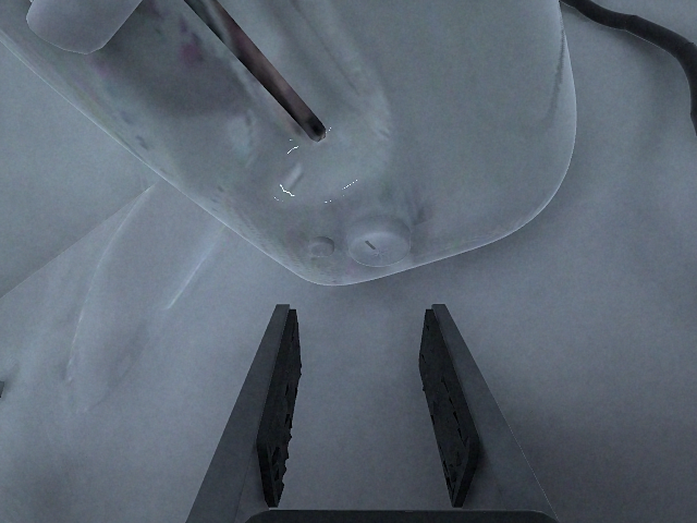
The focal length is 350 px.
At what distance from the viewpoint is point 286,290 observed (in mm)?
207

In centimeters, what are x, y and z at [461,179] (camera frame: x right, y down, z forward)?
(3.1, -2.2, 9.6)

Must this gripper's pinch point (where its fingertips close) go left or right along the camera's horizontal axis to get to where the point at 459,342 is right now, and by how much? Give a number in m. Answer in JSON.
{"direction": "right", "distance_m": 0.025}

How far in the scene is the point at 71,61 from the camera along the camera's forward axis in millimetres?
74

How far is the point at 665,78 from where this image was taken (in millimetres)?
134

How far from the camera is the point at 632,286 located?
11.2cm

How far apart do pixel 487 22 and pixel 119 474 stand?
29.4cm

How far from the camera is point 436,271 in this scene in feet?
0.508

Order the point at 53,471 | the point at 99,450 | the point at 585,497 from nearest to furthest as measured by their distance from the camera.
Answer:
the point at 585,497, the point at 99,450, the point at 53,471

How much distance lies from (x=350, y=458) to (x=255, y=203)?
0.348 ft

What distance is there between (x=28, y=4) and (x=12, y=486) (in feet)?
1.334

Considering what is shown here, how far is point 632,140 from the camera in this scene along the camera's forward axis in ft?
0.432

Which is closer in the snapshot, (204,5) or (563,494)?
(204,5)

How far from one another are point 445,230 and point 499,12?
0.059 metres

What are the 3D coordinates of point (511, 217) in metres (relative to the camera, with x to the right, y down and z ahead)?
(0.052, -0.014, 0.111)

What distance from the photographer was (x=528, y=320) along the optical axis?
12.4 cm

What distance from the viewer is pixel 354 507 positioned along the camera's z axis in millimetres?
130

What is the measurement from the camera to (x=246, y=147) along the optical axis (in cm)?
9.9

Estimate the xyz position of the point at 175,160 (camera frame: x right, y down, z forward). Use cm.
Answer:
(-4.6, -2.7, 9.4)

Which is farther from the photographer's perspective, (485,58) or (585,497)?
(585,497)

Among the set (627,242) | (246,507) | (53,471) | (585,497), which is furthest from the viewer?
(53,471)

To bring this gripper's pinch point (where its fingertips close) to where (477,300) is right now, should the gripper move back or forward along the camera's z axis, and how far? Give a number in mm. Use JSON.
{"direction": "forward", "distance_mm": 28}

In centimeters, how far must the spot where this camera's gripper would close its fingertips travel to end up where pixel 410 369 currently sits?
4.2

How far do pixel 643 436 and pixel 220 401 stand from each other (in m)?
0.187

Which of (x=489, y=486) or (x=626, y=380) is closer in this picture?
(x=489, y=486)

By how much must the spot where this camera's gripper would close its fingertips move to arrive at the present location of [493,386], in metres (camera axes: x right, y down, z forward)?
(0.047, 0.019, 0.011)

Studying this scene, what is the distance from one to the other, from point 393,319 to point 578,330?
6.9cm
